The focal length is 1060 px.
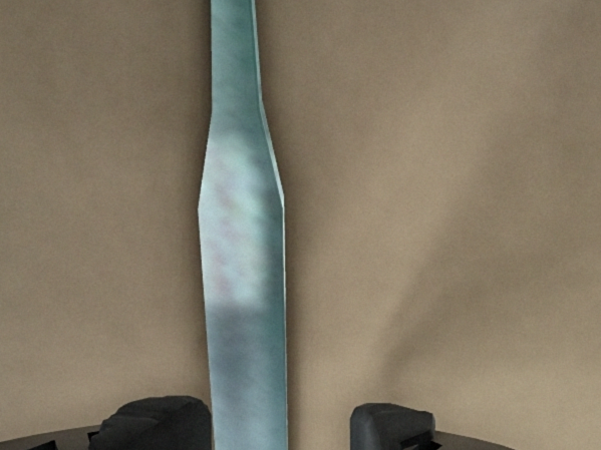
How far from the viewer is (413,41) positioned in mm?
121

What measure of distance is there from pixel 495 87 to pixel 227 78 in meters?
0.031

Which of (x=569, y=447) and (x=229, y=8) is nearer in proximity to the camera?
(x=229, y=8)

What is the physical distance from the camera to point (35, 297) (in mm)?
134

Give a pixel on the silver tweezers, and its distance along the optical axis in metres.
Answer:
[236,134], 0.121 metres

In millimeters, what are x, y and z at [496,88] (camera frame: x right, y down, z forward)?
(23, -16, 123)

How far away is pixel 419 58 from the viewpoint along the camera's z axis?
0.122 meters

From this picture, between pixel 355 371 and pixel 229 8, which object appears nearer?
pixel 229 8

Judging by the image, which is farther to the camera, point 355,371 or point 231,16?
point 355,371

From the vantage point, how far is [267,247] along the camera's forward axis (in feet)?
0.413

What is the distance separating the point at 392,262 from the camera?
0.131 meters

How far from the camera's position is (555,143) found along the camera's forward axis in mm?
125

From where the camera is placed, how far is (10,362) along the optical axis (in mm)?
138

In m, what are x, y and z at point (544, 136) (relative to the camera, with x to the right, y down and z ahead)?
(0.029, -0.010, 0.125)

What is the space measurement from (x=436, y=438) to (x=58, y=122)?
5.7cm

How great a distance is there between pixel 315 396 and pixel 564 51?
54 mm

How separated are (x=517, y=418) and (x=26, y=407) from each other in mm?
65

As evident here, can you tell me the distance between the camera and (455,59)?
12.2 centimetres
